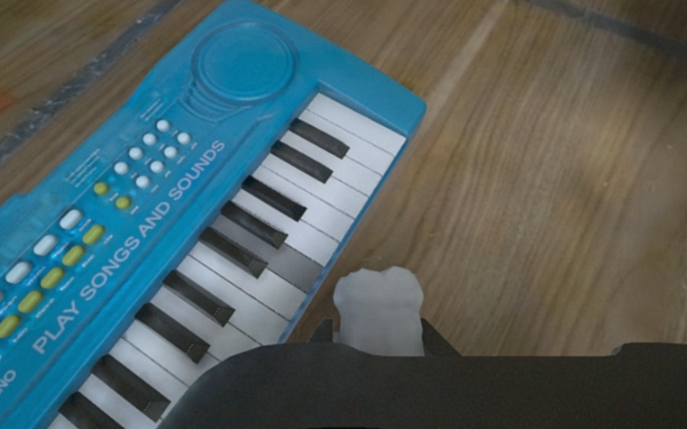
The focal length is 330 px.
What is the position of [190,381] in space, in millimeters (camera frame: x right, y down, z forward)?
(-73, 80, 155)

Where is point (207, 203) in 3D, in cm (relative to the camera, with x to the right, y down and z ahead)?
(-7.4, -0.6, 17.6)

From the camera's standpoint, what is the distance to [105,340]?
0.151m

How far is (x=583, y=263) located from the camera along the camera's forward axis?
0.211 meters

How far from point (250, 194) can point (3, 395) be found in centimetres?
13.9

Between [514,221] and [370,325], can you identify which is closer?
[370,325]

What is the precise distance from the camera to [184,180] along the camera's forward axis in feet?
0.588

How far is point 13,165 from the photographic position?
0.238 metres

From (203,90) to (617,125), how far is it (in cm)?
30.2

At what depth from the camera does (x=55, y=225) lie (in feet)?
0.547

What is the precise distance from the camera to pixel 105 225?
0.553 feet

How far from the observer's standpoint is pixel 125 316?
15.6 cm

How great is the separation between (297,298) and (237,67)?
0.149 metres

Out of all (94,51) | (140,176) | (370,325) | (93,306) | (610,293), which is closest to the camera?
(370,325)

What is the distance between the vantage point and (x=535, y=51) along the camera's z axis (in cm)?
28.0

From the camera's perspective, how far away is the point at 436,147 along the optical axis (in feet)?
0.800

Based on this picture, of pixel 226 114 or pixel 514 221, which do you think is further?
pixel 514 221

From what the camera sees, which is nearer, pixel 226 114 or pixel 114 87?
pixel 226 114

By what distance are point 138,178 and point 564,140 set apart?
28.9 cm

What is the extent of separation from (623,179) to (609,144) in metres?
0.030

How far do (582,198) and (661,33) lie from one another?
196 millimetres

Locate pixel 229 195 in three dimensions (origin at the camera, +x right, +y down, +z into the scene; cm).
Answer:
(-6.4, -1.1, 18.3)

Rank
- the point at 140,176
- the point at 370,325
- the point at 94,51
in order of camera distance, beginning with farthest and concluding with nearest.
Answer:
the point at 94,51
the point at 140,176
the point at 370,325
